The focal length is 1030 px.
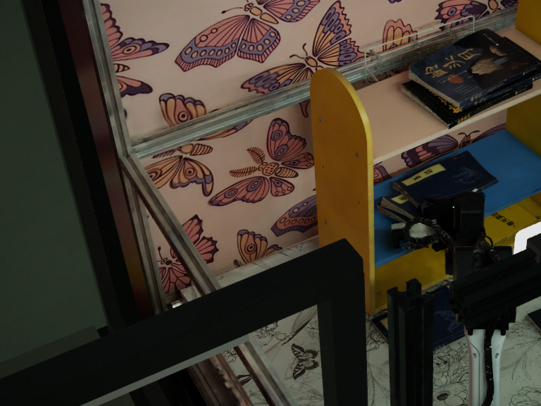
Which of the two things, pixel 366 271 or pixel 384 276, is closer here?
pixel 366 271

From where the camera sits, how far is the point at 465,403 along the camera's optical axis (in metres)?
1.930

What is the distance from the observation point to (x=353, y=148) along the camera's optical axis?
1.883 m

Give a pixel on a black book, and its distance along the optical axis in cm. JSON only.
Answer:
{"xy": [420, 96], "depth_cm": 195.7}

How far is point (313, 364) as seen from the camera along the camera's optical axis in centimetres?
203.2

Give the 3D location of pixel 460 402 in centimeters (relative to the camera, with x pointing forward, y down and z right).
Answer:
(193.3, 37.6, 35.8)

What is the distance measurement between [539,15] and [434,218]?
0.467 meters

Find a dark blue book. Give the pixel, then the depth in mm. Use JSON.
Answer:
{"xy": [432, 185], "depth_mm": 2118}

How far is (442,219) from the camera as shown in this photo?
6.533ft

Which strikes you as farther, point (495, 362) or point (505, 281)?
point (495, 362)

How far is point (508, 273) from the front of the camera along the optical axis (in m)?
0.854

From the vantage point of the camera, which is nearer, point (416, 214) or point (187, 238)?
point (187, 238)

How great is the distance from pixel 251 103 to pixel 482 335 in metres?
0.692

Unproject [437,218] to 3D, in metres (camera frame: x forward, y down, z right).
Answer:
(1.998, 0.030, 0.326)

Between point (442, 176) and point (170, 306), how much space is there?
2.142 feet

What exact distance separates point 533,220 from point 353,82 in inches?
20.21

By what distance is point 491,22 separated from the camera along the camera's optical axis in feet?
7.157

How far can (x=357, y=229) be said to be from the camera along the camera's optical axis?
2006 millimetres

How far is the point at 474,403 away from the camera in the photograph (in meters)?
1.649
